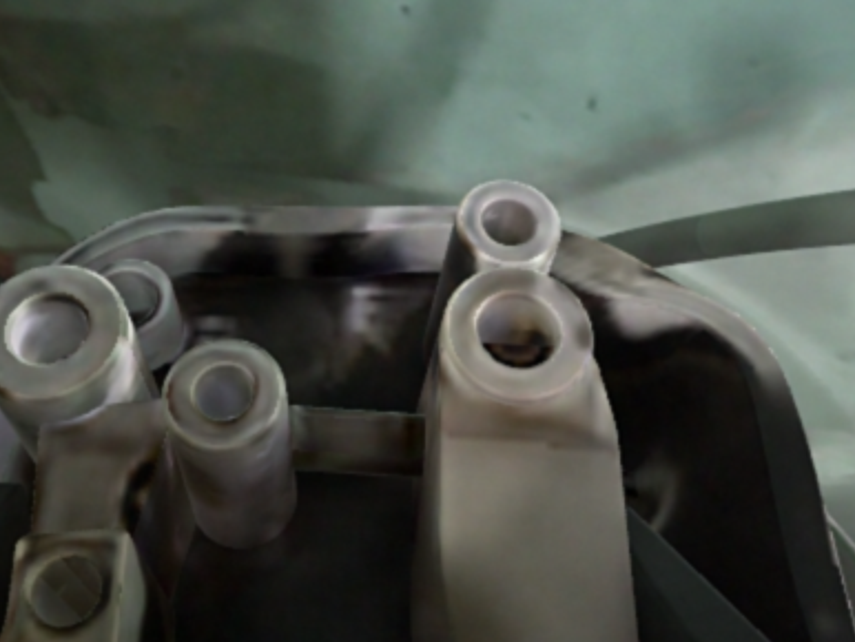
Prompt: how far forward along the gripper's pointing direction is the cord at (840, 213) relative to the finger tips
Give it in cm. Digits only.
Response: 5.8

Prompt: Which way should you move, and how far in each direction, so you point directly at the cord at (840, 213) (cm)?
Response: 8.2 right; 1.0 up

